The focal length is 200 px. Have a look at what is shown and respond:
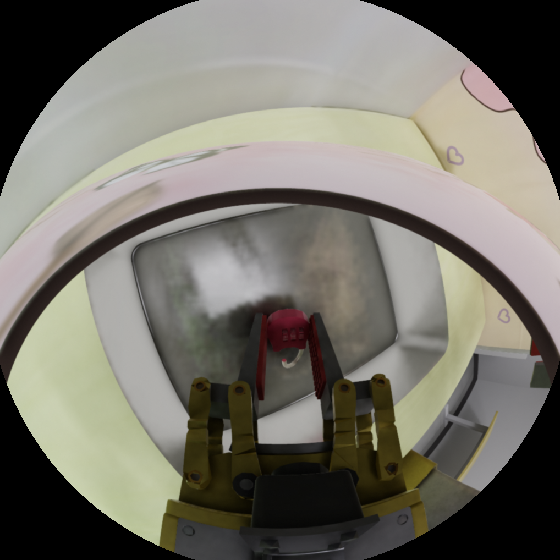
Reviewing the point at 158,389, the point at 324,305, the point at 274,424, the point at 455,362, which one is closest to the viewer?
the point at 158,389

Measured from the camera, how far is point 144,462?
0.11m

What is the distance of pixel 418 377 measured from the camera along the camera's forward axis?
0.13 metres

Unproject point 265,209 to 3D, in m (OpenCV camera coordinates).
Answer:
(-0.013, -0.060, 0.166)

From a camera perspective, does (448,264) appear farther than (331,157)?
Yes

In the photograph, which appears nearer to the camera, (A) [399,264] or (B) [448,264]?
(A) [399,264]

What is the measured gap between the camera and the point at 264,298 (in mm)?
162

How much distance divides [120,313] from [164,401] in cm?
6.5

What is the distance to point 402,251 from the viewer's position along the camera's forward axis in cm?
17.7

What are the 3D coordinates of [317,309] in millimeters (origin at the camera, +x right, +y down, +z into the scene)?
(34, 26, 177)

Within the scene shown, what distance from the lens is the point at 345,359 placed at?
0.601ft

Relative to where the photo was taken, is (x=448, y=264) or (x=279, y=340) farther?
(x=448, y=264)

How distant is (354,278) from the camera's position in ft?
0.63

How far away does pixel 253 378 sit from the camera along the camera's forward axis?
93 mm

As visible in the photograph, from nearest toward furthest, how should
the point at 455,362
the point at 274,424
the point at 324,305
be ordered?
the point at 274,424 → the point at 324,305 → the point at 455,362

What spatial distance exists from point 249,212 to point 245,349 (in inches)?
4.43

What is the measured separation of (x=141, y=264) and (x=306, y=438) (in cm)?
18.1

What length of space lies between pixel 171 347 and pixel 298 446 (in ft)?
0.39

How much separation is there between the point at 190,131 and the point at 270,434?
0.946 feet

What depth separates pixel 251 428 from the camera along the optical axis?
6.6cm

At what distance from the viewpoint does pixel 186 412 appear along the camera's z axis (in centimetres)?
13.1

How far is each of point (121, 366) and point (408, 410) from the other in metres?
0.35

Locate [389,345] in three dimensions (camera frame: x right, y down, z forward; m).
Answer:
(0.128, 0.076, 0.204)
